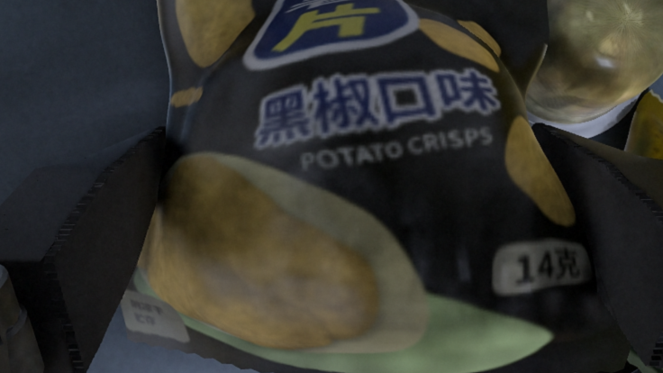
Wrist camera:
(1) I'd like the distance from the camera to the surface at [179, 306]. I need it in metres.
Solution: roughly 0.118m
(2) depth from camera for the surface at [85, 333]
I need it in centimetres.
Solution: roughly 8.3cm
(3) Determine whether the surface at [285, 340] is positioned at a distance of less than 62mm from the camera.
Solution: no
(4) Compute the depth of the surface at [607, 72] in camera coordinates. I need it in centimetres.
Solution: roughly 12.8cm
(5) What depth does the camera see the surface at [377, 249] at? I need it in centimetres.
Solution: roughly 9.6cm
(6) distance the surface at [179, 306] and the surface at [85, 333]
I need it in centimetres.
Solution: roughly 3.5cm
